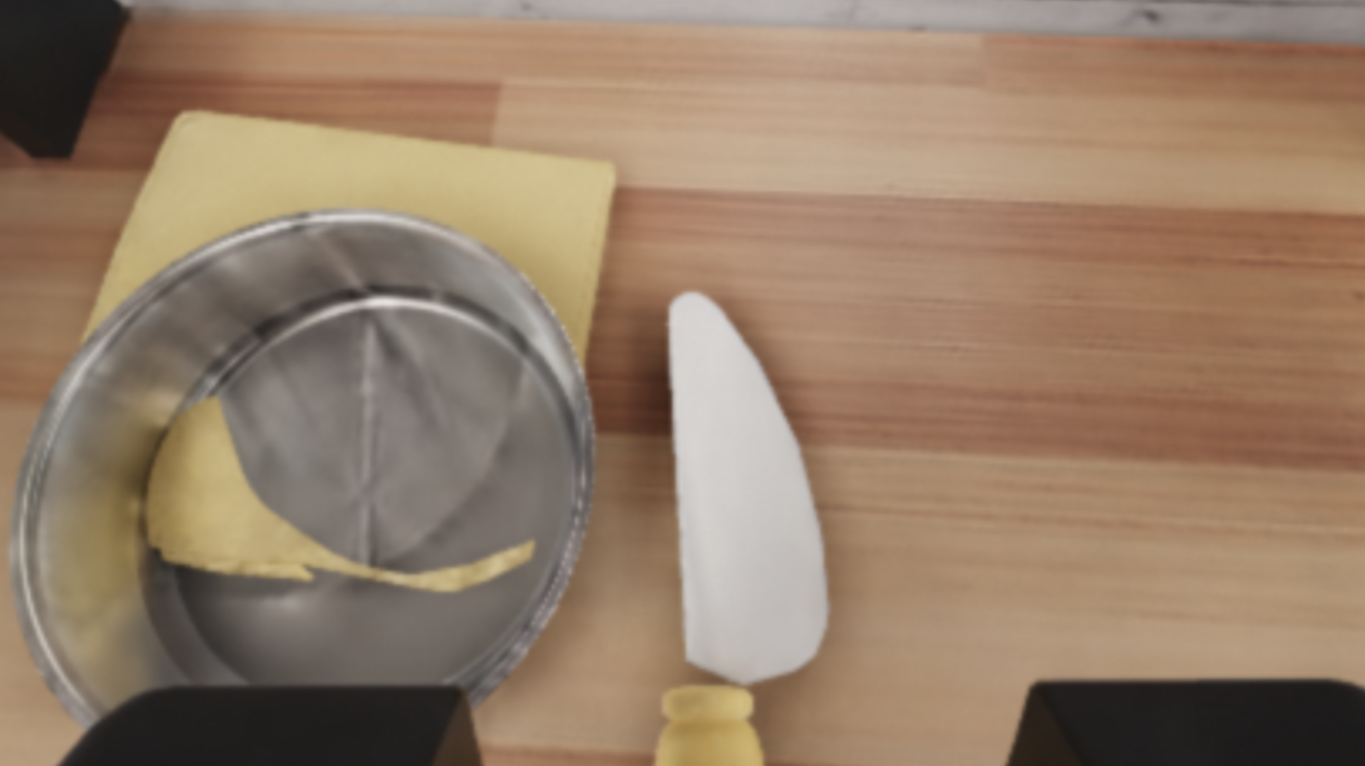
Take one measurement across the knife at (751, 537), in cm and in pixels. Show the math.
True size ≈ 6.4 cm
Edge pixels: (740, 339), (759, 681)
Size in the image = sqrt((759 - 740)^2 + (681 - 339)^2) = 343 px
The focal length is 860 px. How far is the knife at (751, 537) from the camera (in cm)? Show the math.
Depth = focal length * true size / size in the image = 860 * 6.4 / 343 = 16.0 cm
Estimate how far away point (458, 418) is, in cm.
17.9
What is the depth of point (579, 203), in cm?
19.5
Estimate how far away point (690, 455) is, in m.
0.16
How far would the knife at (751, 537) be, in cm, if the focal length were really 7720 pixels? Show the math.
Depth = focal length * true size / size in the image = 7720 * 6.4 / 343 = 144.0 cm
